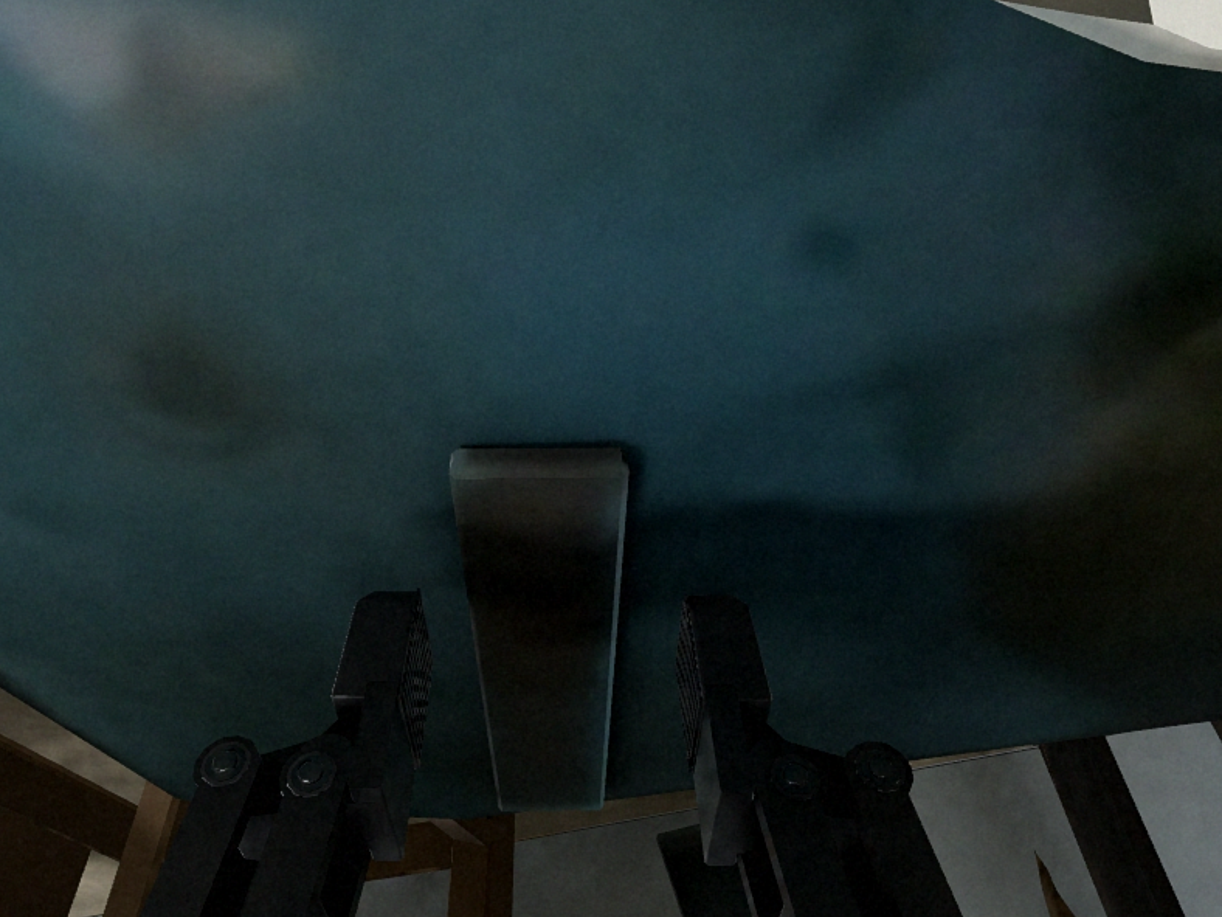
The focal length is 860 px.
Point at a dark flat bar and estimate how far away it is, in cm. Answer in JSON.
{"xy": [537, 595], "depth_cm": 14.5}
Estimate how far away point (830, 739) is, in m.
0.20
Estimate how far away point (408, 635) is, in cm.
11.3
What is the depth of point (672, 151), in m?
0.10
